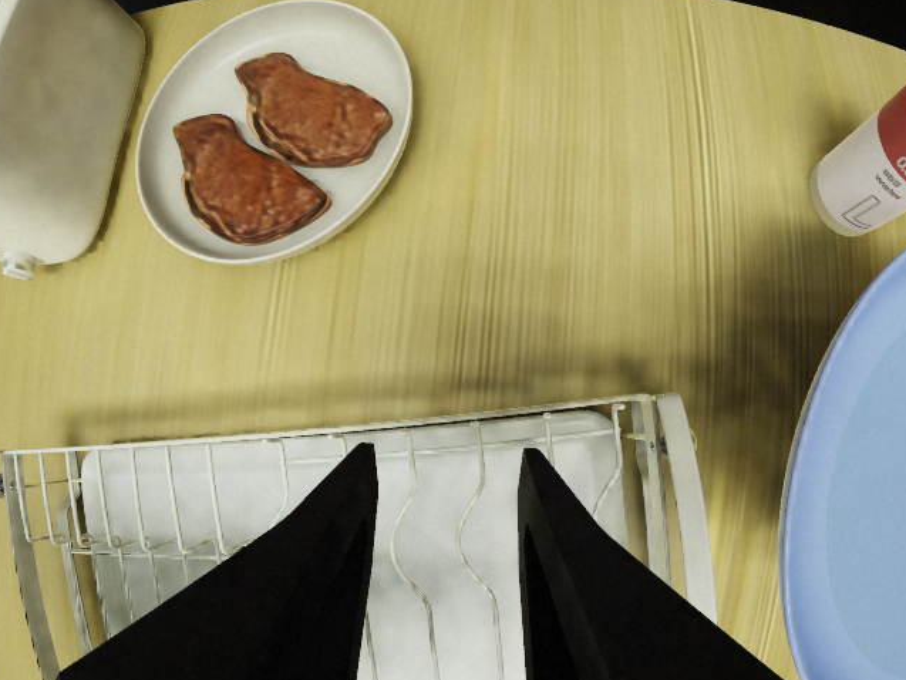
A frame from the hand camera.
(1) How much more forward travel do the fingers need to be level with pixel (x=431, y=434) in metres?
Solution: 0.161 m.
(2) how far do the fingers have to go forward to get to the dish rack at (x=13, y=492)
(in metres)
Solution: 0.099 m.
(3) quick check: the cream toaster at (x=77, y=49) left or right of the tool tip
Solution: Left.
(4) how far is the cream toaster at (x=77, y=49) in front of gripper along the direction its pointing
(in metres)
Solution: 0.289 m.
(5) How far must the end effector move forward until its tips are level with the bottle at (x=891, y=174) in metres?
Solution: 0.179 m.
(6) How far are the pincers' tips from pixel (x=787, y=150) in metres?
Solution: 0.372 m.
